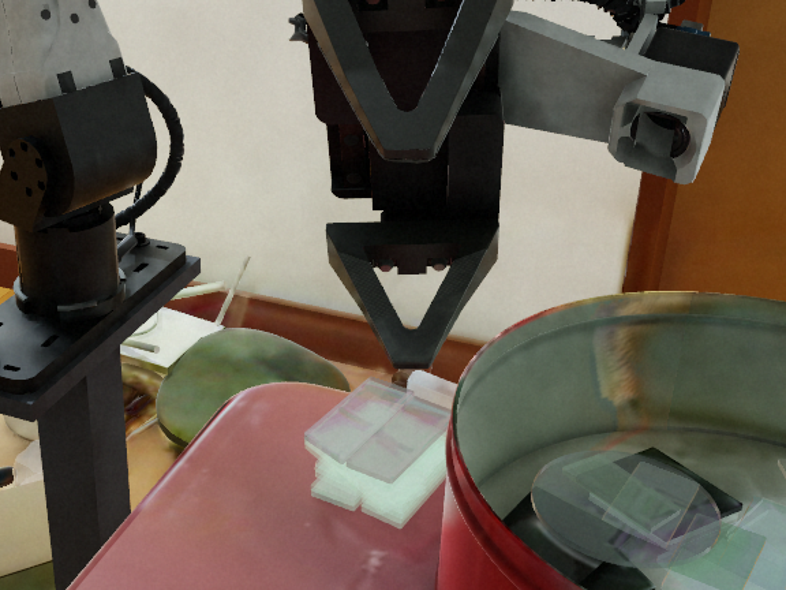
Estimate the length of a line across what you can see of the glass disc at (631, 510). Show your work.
True span: about 8.2 cm
Opposite edges: (530, 490), (720, 528)
Apparent span = sqrt((720 - 530)^2 + (528 - 490)^2) = 194 px
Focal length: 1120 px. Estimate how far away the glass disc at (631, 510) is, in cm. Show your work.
Distance from the camera = focal length * true span / apparent span = 1120 * 8.2 / 194 = 47.3 cm
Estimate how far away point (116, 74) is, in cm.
64.3
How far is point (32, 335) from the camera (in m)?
0.671
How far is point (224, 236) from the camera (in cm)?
176.8
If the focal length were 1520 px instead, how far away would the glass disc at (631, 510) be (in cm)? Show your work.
Distance from the camera = focal length * true span / apparent span = 1520 * 8.2 / 194 = 64.2 cm
